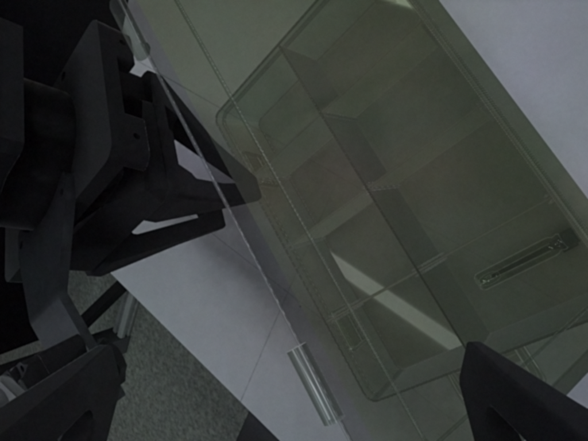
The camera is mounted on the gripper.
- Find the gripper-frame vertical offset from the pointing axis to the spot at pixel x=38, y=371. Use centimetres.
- 1.4 cm down.
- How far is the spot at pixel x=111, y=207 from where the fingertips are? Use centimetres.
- 9.6 cm.
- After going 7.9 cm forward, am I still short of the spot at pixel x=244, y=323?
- Yes.
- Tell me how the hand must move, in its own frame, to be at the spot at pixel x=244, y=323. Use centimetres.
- 3.6 cm to the left, 14.2 cm down and 18.2 cm forward.
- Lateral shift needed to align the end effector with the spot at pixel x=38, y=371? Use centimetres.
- 7.2 cm to the left.
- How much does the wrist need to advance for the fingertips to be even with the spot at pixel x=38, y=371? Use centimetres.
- 1.1 cm.
